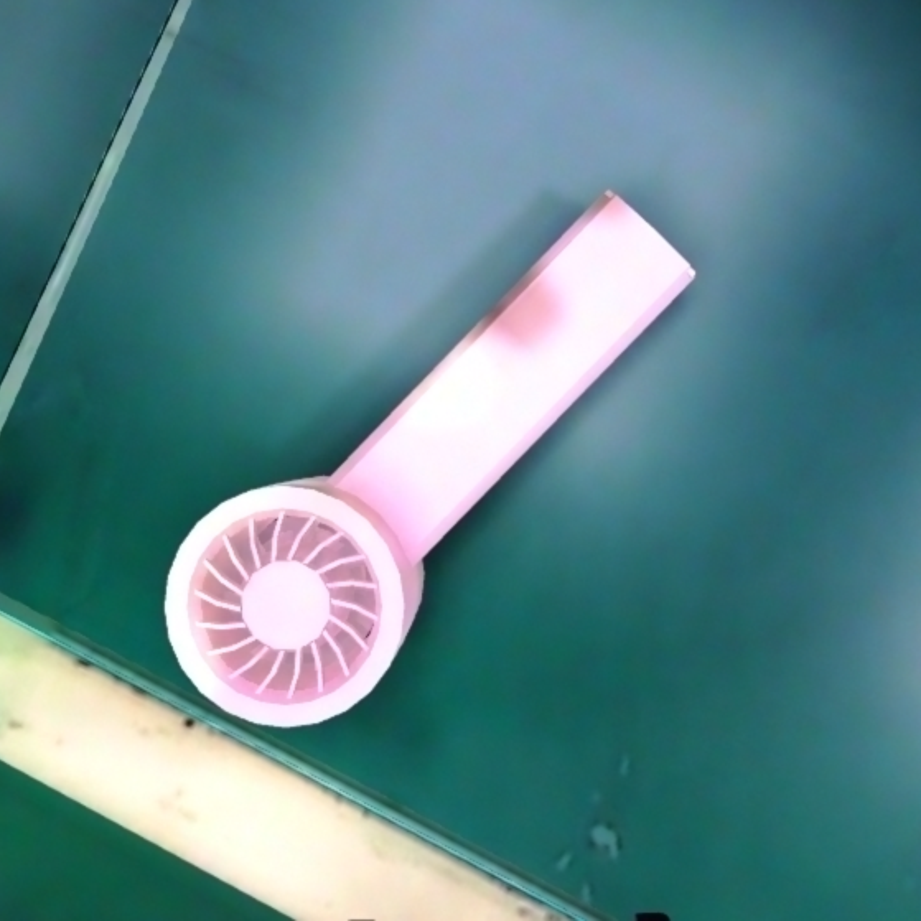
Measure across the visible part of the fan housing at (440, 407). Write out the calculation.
Actual span ~ 16.8 cm
Edges: (211, 700), (610, 191)
Span in the image = sqrt((610 - 211)**2 + (700 - 191)**2) = 647 px
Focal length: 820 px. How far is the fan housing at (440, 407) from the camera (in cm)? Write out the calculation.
Depth = focal length * actual span / span in the image = 820 * 16.8 / 647 = 21.3 cm
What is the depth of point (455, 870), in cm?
25.5
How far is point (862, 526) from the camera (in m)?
0.241
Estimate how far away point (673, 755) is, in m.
0.248
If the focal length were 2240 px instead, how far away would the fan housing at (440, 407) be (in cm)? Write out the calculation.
Depth = focal length * actual span / span in the image = 2240 * 16.8 / 647 = 58.2 cm
